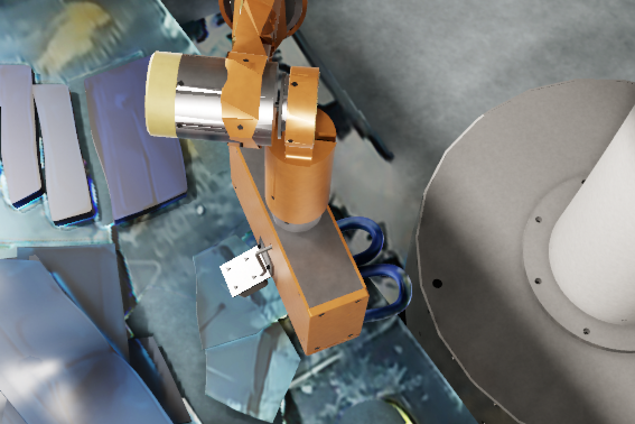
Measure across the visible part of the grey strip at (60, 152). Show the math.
True span: about 3.1 cm
Edge pixels: (44, 156), (80, 148)
Span in pixels = sqrt((80 - 44)^2 + (156 - 148)^2) = 37 px
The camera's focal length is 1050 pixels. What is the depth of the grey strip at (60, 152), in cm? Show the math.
Distance from the camera = focal length * true span / span in pixels = 1050 * 3.1 / 37 = 88.0 cm
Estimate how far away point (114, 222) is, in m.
0.892
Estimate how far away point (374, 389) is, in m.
0.854
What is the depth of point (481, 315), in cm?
131.5
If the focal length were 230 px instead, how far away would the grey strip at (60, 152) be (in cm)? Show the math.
Distance from the camera = focal length * true span / span in pixels = 230 * 3.1 / 37 = 19.3 cm
